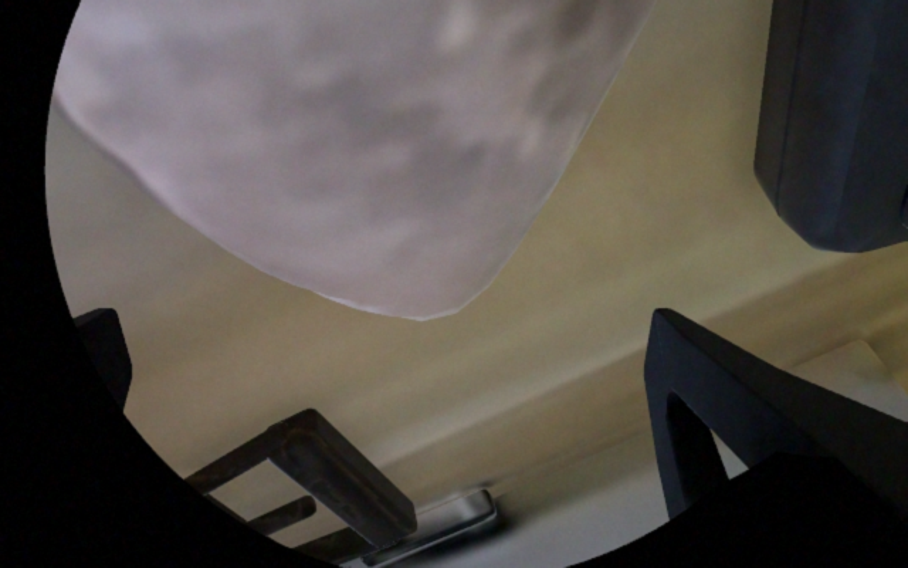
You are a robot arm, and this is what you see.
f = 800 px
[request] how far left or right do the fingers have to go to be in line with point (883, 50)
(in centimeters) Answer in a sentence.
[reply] The lateral offset of point (883, 50) from the gripper fingertips is 9.3 cm to the right.
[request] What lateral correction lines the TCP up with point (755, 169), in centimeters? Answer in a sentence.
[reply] Measured left/right from the fingertips, point (755, 169) sits 9.0 cm to the right.
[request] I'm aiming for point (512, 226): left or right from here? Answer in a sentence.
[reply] The side of the gripper that point (512, 226) is on is the right.
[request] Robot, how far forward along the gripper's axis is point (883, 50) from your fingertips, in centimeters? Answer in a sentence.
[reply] The axial distance from the jaws to point (883, 50) is 4.2 cm.
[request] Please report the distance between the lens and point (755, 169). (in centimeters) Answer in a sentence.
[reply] From the lens, point (755, 169) is about 20.7 cm away.
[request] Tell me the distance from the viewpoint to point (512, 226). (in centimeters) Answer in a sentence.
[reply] The picture puts point (512, 226) at a depth of 14.2 cm.
